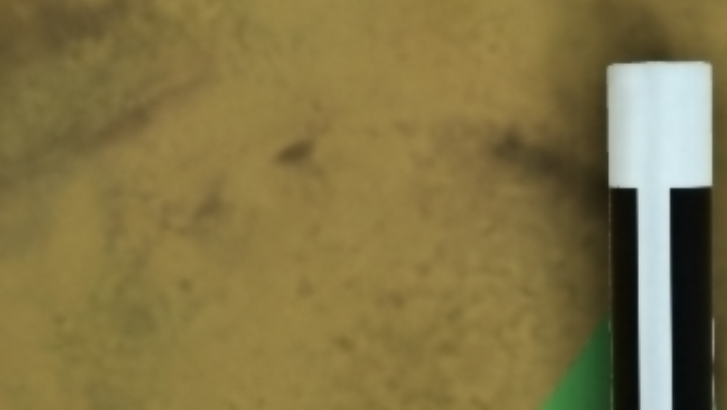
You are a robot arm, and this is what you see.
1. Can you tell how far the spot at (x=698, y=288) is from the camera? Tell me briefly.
The depth of the spot at (x=698, y=288) is 24.5 centimetres.
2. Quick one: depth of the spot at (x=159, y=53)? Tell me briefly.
From where the picture was taken, the spot at (x=159, y=53) is about 26.0 centimetres away.
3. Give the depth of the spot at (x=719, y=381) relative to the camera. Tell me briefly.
The distance from the camera to the spot at (x=719, y=381) is 26.2 centimetres.
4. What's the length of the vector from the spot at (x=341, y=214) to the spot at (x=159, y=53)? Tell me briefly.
The estimated distance from the spot at (x=159, y=53) to the spot at (x=341, y=214) is 4.3 centimetres.
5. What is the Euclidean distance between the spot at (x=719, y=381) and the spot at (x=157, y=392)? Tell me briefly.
The 3D distance between the spot at (x=719, y=381) and the spot at (x=157, y=392) comes to 9.9 centimetres.
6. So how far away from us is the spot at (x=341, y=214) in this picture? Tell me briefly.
The distance between the lens and the spot at (x=341, y=214) is 26.1 centimetres.
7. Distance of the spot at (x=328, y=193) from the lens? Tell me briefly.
The z-distance from the camera to the spot at (x=328, y=193) is 26.1 centimetres.
